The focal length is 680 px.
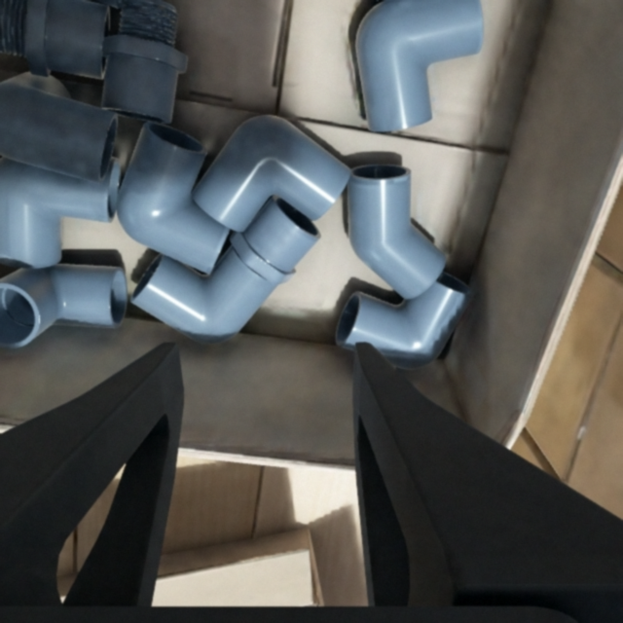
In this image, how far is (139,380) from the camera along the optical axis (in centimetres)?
10.5

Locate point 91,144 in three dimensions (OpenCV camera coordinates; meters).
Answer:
(-0.074, -0.057, 0.231)

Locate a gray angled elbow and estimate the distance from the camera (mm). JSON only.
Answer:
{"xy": [385, 213], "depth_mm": 271}

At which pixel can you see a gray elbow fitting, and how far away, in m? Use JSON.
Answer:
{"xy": [240, 175], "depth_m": 0.260}

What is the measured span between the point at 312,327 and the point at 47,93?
149mm

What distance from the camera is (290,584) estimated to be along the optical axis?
0.328 m

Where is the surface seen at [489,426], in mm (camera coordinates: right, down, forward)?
(67, 44, 257)

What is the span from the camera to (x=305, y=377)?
291mm

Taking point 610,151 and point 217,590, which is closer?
point 610,151

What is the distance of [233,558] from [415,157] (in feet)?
0.778

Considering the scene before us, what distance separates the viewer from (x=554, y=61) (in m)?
0.260

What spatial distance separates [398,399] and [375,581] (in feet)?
0.106

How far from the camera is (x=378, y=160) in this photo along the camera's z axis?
11.35 inches

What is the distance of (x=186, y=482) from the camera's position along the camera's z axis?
368mm

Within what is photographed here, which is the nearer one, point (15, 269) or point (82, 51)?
point (82, 51)

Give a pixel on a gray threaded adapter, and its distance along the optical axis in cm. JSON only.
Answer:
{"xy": [132, 68], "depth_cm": 24.3}

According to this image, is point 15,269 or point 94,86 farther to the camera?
point 15,269

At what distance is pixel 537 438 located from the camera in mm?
349

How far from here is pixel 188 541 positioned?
15.19 inches

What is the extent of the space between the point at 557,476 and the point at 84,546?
10.07 inches
